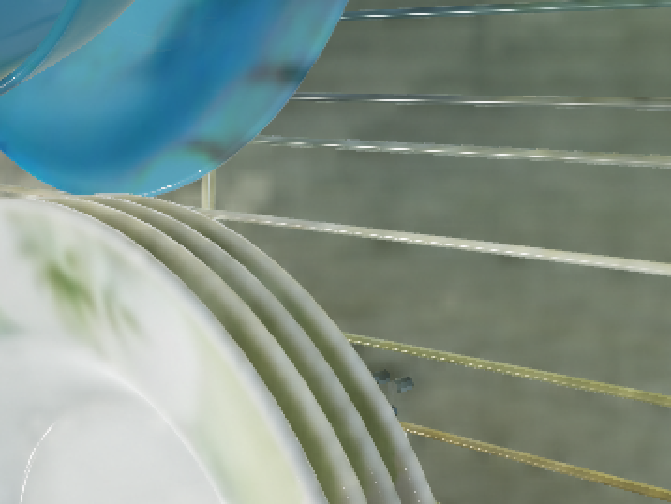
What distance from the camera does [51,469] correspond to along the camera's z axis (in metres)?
0.266

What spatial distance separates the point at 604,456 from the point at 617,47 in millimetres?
124

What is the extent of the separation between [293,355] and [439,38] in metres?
0.171

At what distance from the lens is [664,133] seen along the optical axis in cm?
28.4

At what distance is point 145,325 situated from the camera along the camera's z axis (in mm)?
196

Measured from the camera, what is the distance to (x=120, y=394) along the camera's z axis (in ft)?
0.792

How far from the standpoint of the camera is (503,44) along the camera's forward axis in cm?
31.6

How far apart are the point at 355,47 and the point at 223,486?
203mm

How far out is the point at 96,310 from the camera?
20.7cm

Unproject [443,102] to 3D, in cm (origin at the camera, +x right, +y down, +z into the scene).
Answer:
(2.7, -3.8, 25.3)

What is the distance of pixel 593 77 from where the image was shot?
29.7 cm

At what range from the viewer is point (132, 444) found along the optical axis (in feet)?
0.796

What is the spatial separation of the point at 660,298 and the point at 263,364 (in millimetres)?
150

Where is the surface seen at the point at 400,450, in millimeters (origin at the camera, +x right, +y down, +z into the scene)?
(12, 37, 187)

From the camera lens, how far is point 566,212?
0.306 m

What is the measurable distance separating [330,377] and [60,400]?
0.100m

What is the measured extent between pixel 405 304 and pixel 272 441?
0.591 ft

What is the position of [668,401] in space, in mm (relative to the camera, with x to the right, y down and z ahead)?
(74, 34, 220)
